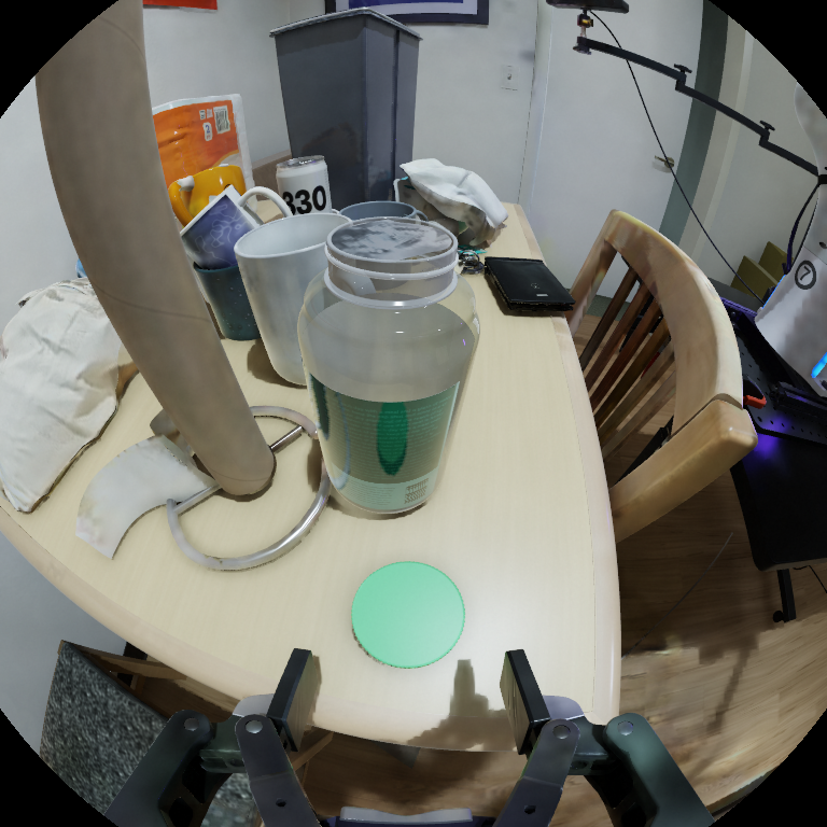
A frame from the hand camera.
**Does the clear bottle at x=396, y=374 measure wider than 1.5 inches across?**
Yes

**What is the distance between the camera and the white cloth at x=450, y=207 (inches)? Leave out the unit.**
16.1

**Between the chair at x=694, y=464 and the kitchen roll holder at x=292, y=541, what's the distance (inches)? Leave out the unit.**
9.8

